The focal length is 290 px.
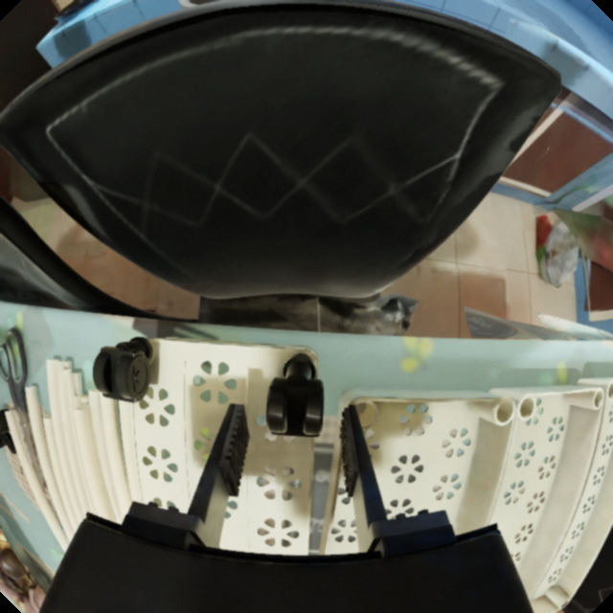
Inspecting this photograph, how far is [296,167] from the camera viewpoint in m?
0.208

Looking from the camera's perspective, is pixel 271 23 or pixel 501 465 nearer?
pixel 271 23

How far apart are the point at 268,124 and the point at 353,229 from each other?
0.440 feet

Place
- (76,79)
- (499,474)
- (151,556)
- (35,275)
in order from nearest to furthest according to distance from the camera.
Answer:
(151,556) < (76,79) < (499,474) < (35,275)

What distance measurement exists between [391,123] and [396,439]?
0.236 metres

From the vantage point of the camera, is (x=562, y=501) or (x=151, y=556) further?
(x=562, y=501)

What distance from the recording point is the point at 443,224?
0.767ft

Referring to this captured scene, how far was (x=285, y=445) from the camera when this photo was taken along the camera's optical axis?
0.167 m

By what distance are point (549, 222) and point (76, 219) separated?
4.835 feet

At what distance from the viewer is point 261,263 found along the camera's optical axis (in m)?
0.375

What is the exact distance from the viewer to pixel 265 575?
2.05 inches

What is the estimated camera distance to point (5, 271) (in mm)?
238

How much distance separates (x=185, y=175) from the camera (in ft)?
0.673

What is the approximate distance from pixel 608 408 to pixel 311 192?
43.9 centimetres

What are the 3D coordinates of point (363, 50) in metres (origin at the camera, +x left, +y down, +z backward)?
(-0.032, -0.144, -0.115)

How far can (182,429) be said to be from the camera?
168 millimetres

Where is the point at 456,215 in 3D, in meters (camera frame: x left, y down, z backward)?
(-0.131, -0.080, -0.220)
